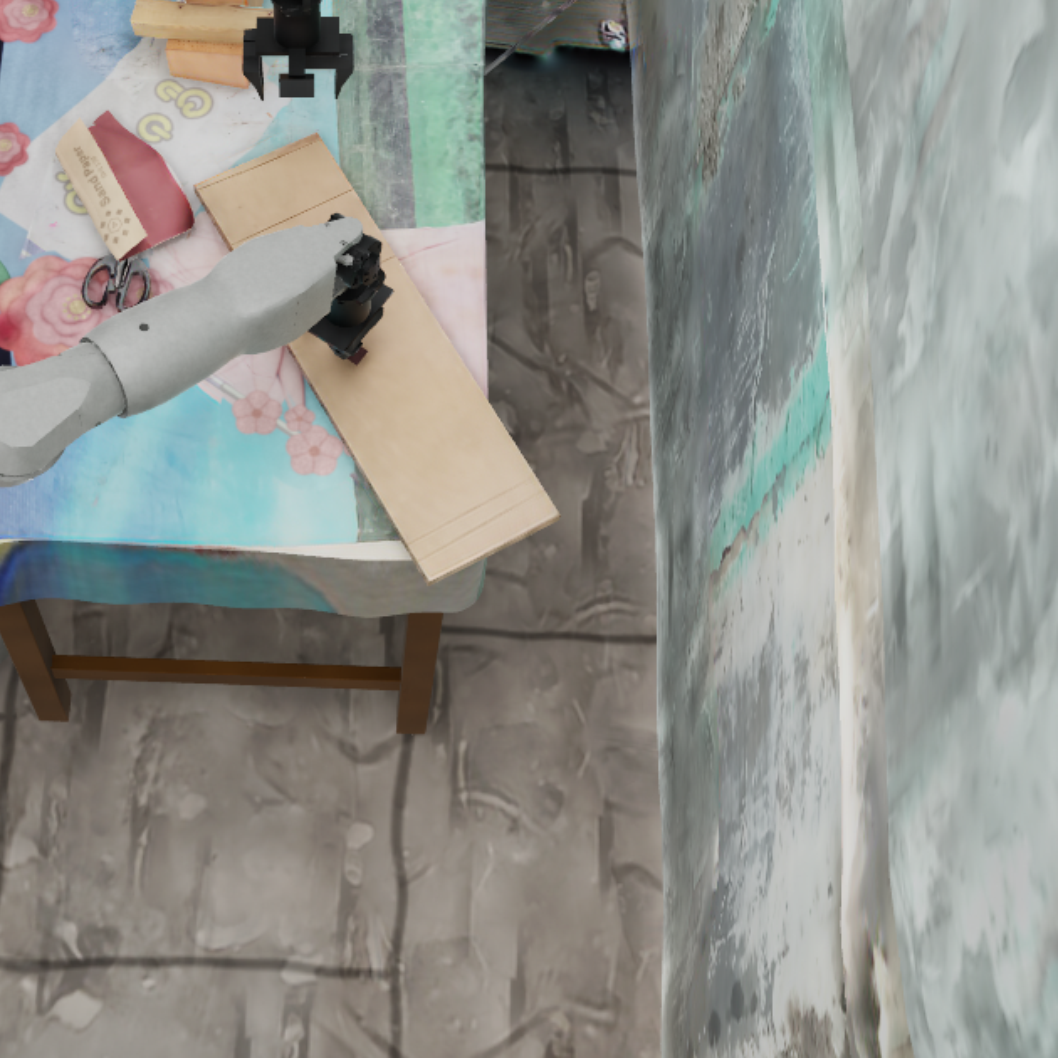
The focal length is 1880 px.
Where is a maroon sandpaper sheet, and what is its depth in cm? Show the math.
Position in the image: (135, 224)
Endpoints: (82, 203), (163, 157)
Span in pixels = sqrt((163 - 82)^2 + (203 - 157)^2) = 93 px
True span: about 12.7 cm
Distance = focal length * true span / span in pixels = 1880 * 12.7 / 93 = 256.7 cm
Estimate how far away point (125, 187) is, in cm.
242.0
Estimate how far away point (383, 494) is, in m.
2.23
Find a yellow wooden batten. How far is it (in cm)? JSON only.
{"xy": [150, 19], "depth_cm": 245.3}
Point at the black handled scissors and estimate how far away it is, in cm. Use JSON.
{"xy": [128, 272], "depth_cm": 235.8}
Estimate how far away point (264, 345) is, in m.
2.04
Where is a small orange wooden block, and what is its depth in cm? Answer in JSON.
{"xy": [215, 52], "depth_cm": 245.9}
